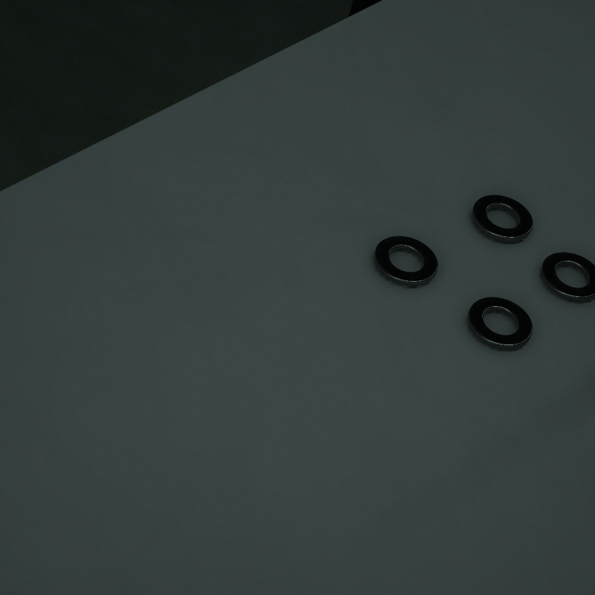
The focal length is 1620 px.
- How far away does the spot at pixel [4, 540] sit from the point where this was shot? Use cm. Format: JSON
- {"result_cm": 39.6}
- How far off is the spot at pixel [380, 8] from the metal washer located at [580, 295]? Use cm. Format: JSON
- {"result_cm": 14.7}
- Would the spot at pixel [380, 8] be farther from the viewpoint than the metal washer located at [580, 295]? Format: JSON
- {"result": true}
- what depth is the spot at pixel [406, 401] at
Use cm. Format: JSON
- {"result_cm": 45.5}
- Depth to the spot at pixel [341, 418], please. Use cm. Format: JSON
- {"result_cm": 44.5}
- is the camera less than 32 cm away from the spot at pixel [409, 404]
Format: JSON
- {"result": false}
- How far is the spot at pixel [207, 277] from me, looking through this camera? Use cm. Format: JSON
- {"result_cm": 47.2}
